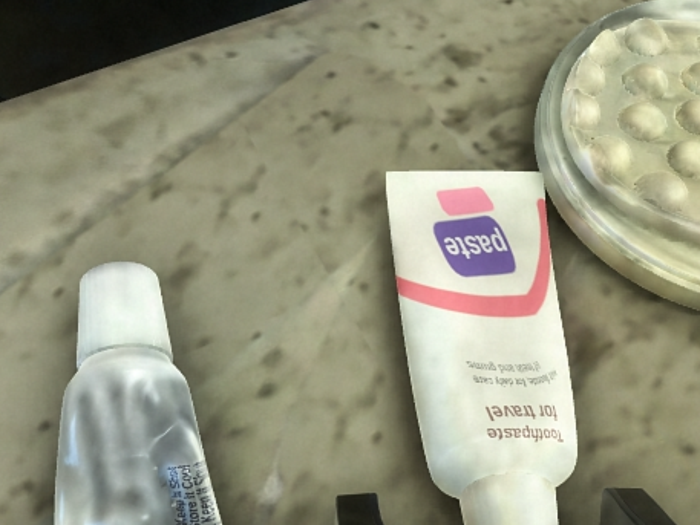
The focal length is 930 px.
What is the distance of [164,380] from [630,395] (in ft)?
0.317

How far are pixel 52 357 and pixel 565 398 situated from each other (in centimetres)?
10.5

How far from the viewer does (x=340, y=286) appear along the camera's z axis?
0.679 feet

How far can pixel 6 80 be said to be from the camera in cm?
33.1

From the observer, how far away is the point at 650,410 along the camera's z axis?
194 mm

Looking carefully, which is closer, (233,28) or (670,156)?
(670,156)

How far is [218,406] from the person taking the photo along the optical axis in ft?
0.626

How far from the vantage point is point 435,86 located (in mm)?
239

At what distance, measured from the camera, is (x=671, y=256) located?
202mm

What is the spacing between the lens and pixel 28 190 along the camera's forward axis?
217 mm

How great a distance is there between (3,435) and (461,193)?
112 mm

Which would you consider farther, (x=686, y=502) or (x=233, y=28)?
(x=233, y=28)

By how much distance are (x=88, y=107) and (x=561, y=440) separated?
14.0 cm

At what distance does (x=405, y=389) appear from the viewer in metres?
0.194

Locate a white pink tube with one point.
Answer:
(503,403)

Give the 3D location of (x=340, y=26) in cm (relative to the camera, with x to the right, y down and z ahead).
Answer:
(-0.2, -6.2, 24.9)

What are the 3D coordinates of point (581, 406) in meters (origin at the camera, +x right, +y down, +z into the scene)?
(0.048, 0.030, 0.194)
